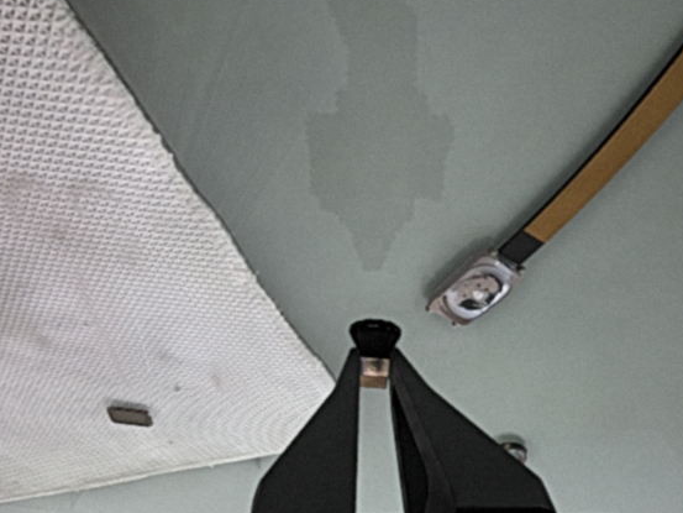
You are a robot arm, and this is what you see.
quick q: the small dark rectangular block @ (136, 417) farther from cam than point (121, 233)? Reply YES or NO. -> YES.
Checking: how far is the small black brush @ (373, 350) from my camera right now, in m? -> ~0.141 m.
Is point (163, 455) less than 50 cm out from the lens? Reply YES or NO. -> YES.
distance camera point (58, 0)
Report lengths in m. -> ~0.116 m.
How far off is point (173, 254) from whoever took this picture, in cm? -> ~17.2 cm.
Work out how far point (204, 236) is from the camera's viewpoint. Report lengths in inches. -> ~6.5 in.
